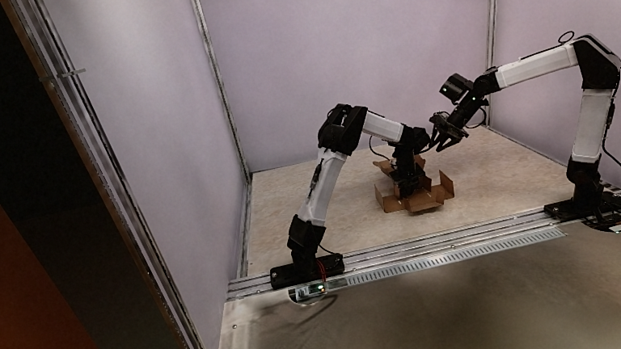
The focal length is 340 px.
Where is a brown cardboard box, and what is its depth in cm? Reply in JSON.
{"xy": [389, 201], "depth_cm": 116.8}
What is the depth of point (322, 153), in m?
0.867
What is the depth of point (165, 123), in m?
0.736
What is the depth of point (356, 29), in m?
1.434
